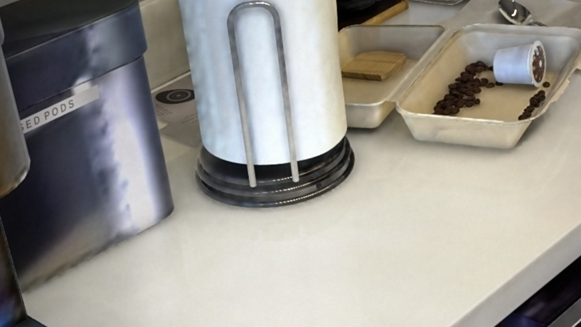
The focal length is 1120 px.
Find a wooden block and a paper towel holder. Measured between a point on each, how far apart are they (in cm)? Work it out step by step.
Wooden block: pixel (371, 60), depth ≈ 133.7 cm
Paper towel holder: pixel (263, 172), depth ≈ 111.5 cm
Gap across the image ≈ 20.6 cm
Depth gap = 133.7 - 111.5 = 22.2 cm
Total distance = sqrt(gap across the image^2 + depth gap^2) = sqrt(20.6^2 + 22.2^2) = 30.3 cm
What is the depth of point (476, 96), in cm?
124.9
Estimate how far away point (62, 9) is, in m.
1.018
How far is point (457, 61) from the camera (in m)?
1.298
